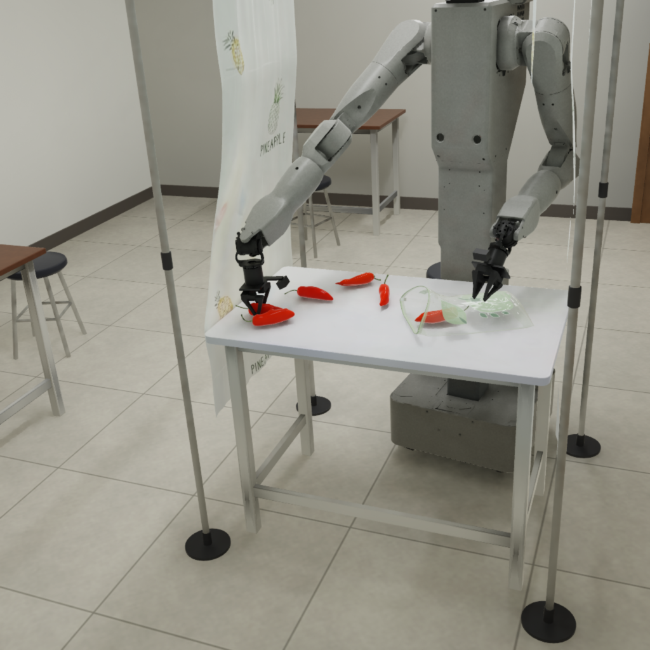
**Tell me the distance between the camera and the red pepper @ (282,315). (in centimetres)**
240 centimetres.

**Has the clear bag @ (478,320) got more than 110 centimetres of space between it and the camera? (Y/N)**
Y.

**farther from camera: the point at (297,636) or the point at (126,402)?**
The point at (126,402).

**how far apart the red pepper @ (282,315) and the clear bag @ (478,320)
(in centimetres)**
58 centimetres.

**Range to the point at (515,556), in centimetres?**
234 centimetres.

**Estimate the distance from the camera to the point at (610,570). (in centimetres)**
245 centimetres.

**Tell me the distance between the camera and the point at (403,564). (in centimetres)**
252 centimetres.

